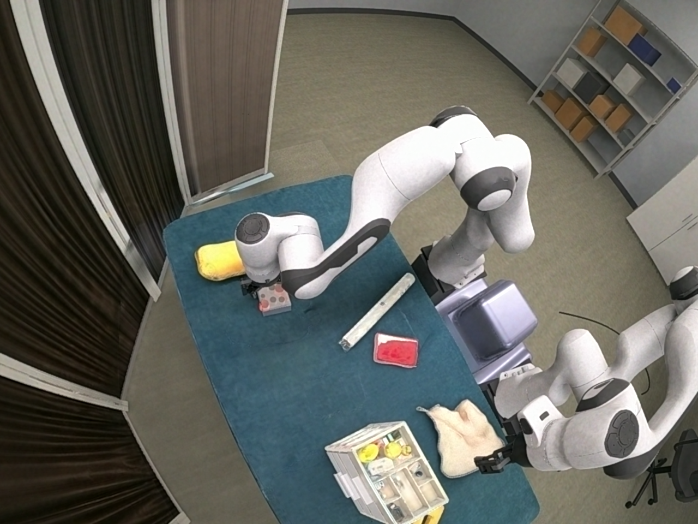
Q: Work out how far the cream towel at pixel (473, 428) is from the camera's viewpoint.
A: Around 897 mm.
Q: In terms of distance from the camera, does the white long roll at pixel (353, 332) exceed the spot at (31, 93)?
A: Yes.
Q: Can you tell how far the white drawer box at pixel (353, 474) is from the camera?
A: Around 656 mm.
